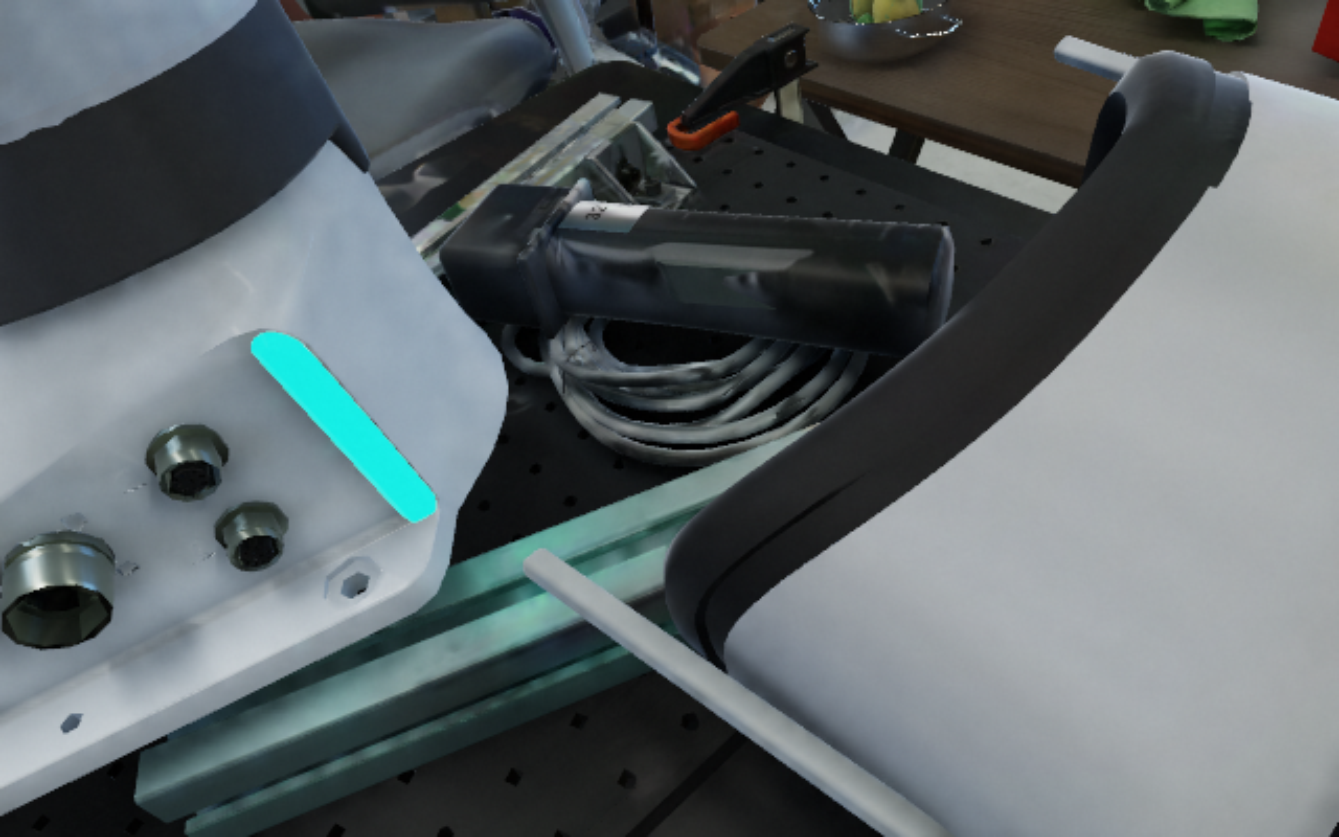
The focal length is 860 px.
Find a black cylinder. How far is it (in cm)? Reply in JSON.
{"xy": [793, 291], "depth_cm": 31.8}
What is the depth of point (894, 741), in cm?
13.5
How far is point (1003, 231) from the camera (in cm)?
40.3
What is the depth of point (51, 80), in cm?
16.7
